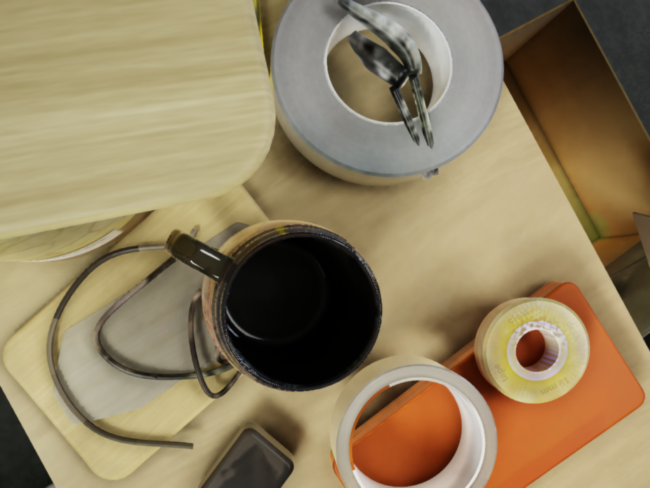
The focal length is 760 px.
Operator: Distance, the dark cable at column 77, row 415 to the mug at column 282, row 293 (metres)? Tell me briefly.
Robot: The distance is about 0.151 m.
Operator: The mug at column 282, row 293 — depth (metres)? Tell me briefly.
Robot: Its depth is about 0.483 m.
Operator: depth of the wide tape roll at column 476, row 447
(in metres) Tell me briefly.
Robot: I'd estimate 0.448 m.
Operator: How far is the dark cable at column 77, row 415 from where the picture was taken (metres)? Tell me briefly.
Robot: Its depth is about 0.480 m.
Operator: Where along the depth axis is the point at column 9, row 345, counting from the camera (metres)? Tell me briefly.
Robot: 0.485 m.
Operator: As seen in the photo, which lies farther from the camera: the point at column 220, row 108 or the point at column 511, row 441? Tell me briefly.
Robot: The farther one is the point at column 511, row 441.
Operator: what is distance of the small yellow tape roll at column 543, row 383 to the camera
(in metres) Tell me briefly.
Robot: It's roughly 0.464 m from the lens.
